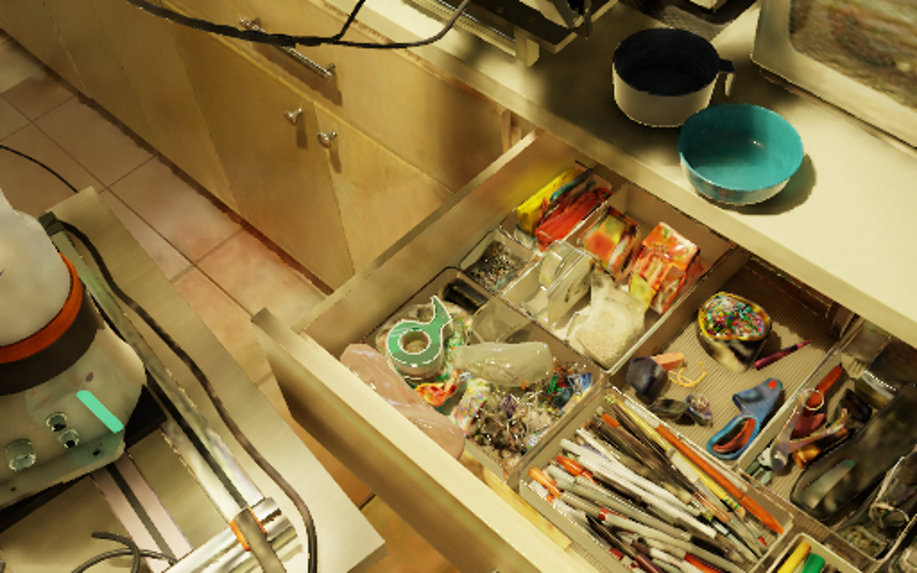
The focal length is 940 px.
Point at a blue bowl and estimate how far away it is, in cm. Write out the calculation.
Pixel: (713, 160)
Endpoints: (679, 153), (804, 153)
Apparent size = 804 - 679 = 125 px
Actual size ≈ 11.5 cm
Depth = focal length · actual size / apparent size = 940 · 11.5 / 125 = 86.5 cm
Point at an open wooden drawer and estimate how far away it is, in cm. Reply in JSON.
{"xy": [393, 455], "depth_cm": 85.5}
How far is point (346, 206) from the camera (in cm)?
157.9
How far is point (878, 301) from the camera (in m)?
0.83
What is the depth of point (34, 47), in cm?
237.8
